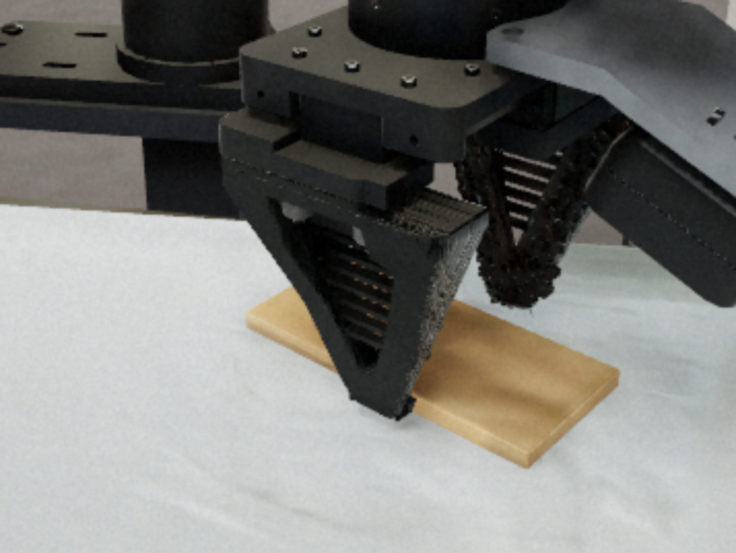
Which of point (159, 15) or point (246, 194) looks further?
point (159, 15)

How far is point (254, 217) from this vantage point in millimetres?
297

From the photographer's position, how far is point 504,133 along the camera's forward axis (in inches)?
11.35

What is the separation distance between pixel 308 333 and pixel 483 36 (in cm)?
11.8

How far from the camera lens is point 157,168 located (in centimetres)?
51.7

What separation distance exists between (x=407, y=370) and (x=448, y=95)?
7.9 centimetres

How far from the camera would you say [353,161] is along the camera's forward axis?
27.3 cm

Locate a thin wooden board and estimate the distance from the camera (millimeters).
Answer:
[539,391], 331 millimeters

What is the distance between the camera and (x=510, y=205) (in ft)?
1.190

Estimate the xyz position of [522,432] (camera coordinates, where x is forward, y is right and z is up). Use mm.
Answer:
(316, 40, -40)

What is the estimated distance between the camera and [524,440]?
1.026 ft

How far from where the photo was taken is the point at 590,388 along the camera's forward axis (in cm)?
33.2

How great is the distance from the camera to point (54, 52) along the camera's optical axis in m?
0.512

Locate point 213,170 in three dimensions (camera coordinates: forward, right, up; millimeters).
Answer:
(514, -67, 46)

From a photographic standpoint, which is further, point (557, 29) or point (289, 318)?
point (289, 318)

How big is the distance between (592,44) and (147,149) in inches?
11.58

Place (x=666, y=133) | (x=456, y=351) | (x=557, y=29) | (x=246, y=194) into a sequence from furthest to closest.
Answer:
(x=456, y=351) > (x=246, y=194) > (x=557, y=29) > (x=666, y=133)

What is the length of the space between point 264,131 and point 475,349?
103 mm
